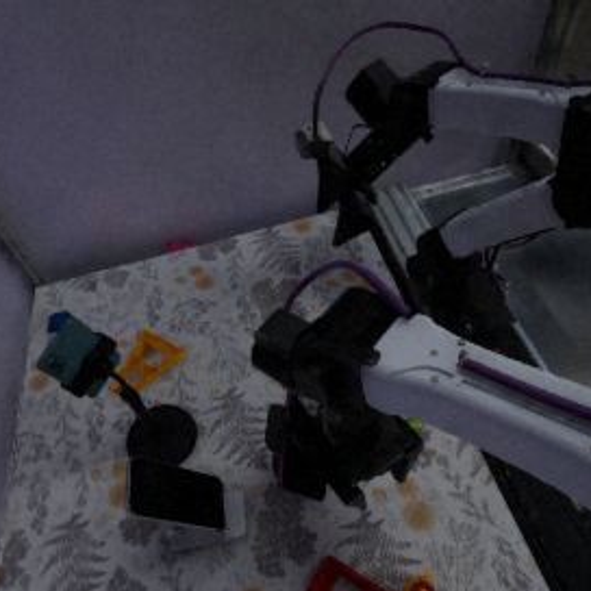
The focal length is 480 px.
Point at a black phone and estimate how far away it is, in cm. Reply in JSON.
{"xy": [198, 492], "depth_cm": 61.5}
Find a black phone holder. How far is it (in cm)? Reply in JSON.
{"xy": [177, 431], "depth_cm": 74.6}
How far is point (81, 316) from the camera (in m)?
0.950
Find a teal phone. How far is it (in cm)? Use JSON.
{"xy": [61, 359], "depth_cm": 55.5}
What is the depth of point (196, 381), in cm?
81.7
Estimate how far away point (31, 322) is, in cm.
96.1
